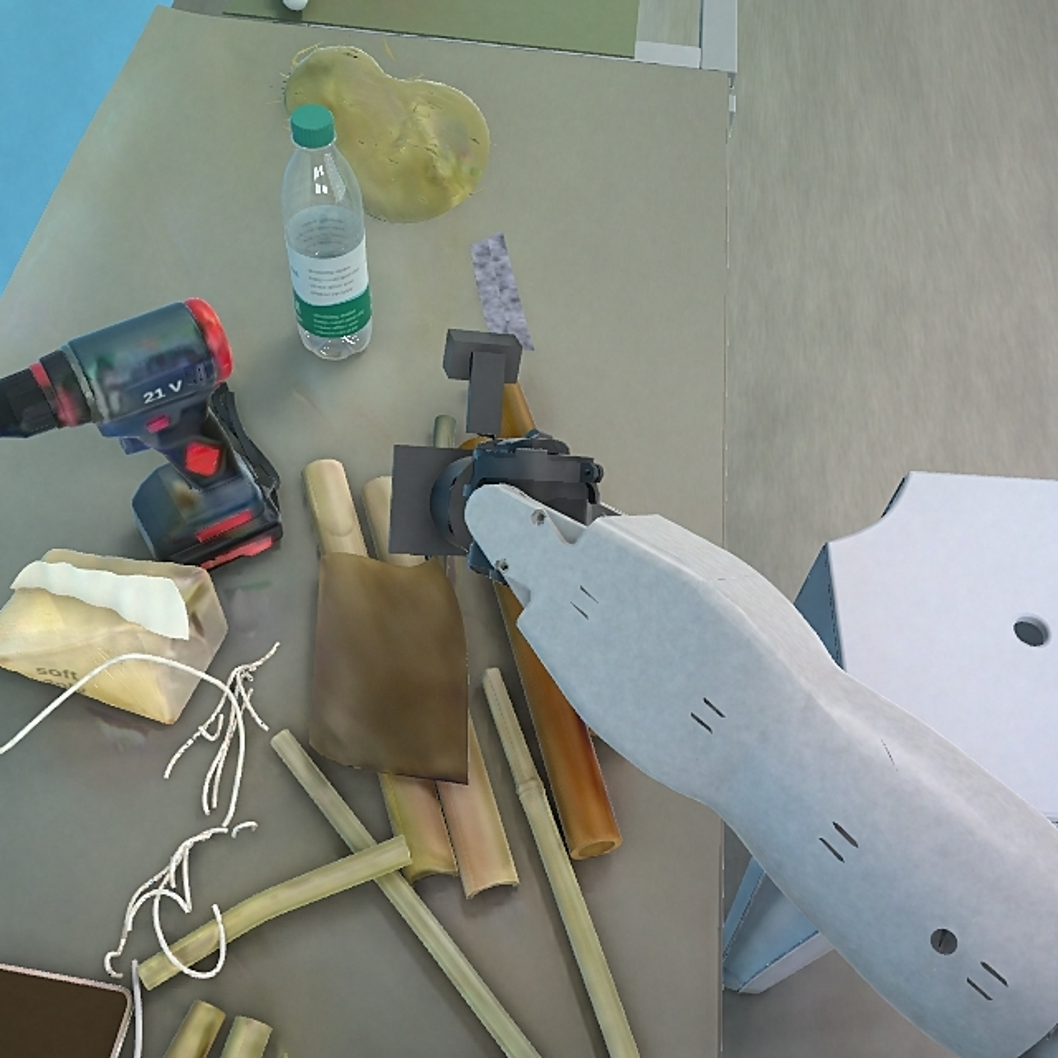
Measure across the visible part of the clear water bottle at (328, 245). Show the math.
Real span ≈ 5.9 cm
Edges: (287, 249), (365, 242)
Span in the image = sqrt((365 - 287)^2 + (249 - 242)^2) = 78 px
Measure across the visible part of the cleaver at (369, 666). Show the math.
Real span ≈ 10.6 cm
Edges: (314, 665), (467, 670)
Span in the image = sqrt((467 - 314)^2 + (670 - 665)^2) = 153 px
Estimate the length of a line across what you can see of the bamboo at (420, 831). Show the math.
Real span ≈ 6.7 cm
Edges: (406, 776), (431, 875)
Span in the image = sqrt((431 - 406)^2 + (875 - 776)^2) = 102 px
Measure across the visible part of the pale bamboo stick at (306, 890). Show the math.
Real span ≈ 11.9 cm
Edges: (223, 926), (407, 847)
Span in the image = sqrt((407 - 223)^2 + (926 - 847)^2) = 200 px
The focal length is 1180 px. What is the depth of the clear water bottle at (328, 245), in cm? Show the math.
Distance = focal length * real span / span in the image = 1180 * 5.9 / 78 = 89.3 cm
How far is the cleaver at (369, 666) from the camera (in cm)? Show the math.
Distance = focal length * real span / span in the image = 1180 * 10.6 / 153 = 81.8 cm
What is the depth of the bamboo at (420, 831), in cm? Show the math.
Distance = focal length * real span / span in the image = 1180 * 6.7 / 102 = 77.5 cm
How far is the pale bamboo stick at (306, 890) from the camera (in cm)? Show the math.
Distance = focal length * real span / span in the image = 1180 * 11.9 / 200 = 70.2 cm
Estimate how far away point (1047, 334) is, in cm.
221.6
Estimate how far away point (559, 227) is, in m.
1.108
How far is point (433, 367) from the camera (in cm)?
99.8
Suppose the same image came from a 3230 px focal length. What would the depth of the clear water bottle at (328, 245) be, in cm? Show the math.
Distance = focal length * real span / span in the image = 3230 * 5.9 / 78 = 244.3 cm
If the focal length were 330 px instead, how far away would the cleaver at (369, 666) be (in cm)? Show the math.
Distance = focal length * real span / span in the image = 330 * 10.6 / 153 = 22.9 cm
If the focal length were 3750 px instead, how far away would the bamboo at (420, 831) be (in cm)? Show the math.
Distance = focal length * real span / span in the image = 3750 * 6.7 / 102 = 246.3 cm
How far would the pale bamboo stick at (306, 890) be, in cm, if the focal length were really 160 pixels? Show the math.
Distance = focal length * real span / span in the image = 160 * 11.9 / 200 = 9.5 cm
